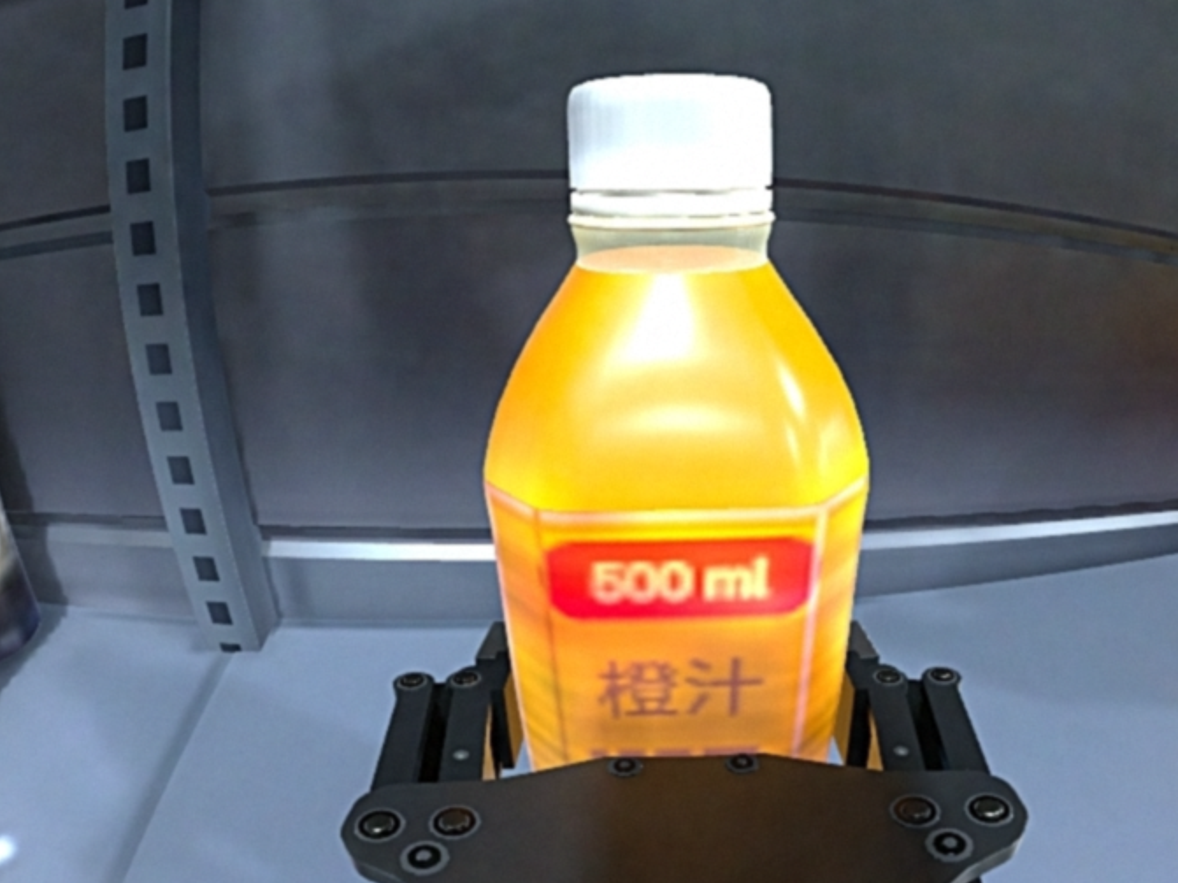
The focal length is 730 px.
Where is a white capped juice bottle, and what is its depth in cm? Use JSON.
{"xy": [732, 557], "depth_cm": 10.4}
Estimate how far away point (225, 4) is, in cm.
22.3
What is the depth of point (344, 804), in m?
0.23
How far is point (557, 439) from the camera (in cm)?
10.1
